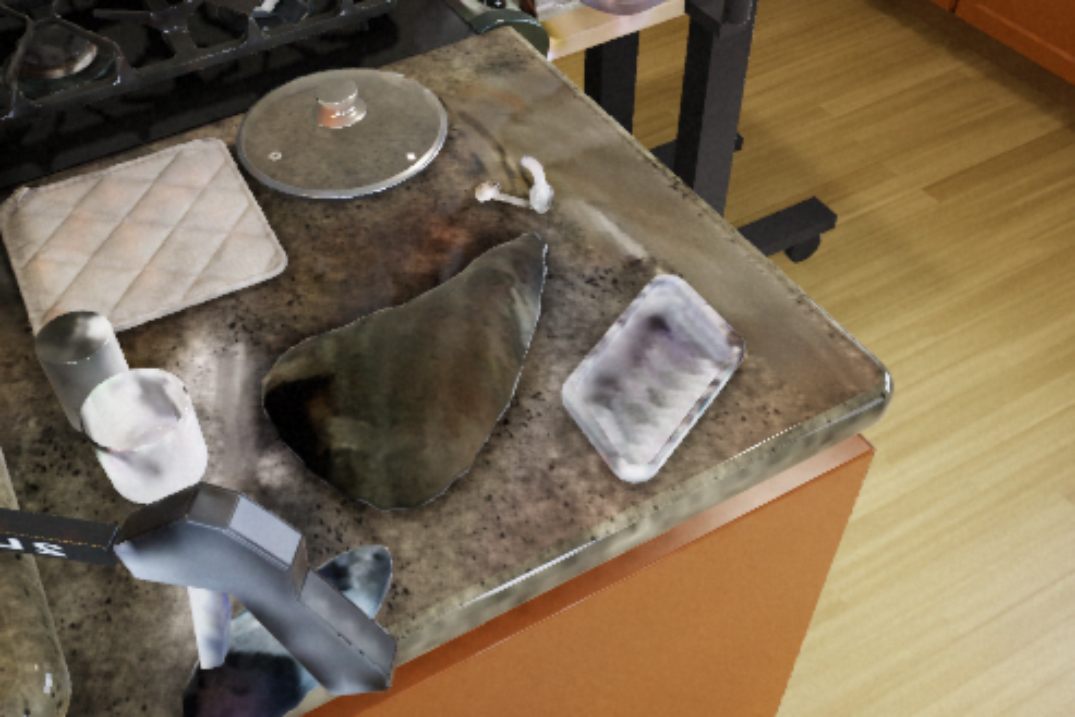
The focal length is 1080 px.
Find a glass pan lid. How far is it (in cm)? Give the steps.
Location: (323, 116)
Opposite edges: (235, 135), (444, 135)
Apparent size = 444 − 235 = 209 px
Physical size ≈ 19.2 cm
Distance from the camera = focal length × physical size / apparent size = 1080 × 19.2 / 209 = 99.2 cm
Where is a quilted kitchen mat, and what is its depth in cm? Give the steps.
Location: (188, 256)
Opposite edges: (15, 277), (254, 200)
Apparent size = √((254 − 15)² + (277 − 200)²) = 251 px
Physical size ≈ 20.6 cm
Distance from the camera = focal length × physical size / apparent size = 1080 × 20.6 / 251 = 88.6 cm
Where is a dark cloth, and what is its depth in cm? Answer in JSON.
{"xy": [441, 371], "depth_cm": 76.5}
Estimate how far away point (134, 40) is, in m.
1.14
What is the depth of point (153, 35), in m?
1.14
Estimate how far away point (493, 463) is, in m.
0.74
